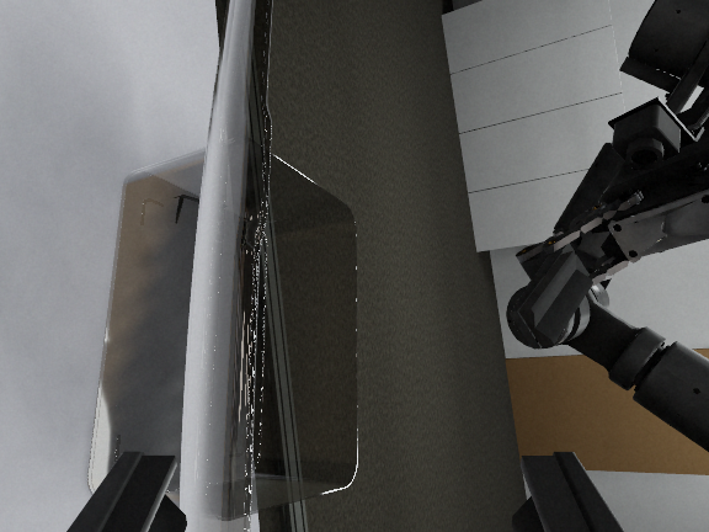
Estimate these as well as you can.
Note to self: check how much farther the surface at 595,179 is from the camera than the surface at 636,132.

by 20.4 centimetres

Range to the surface at 201,132?

The surface at 201,132 sits about 44.8 centimetres away.

Camera-wise, the surface at 600,516 or the surface at 65,308, which is closer?

The surface at 600,516, it seems.

Compute the depth of the surface at 662,5 in camera coordinates.

That's 41.3 centimetres.

I want to know how far the surface at 590,190 is from the camera.

Around 46.7 centimetres.

Say how far the surface at 600,516 is from the surface at 636,132.

Roughly 21.6 centimetres.

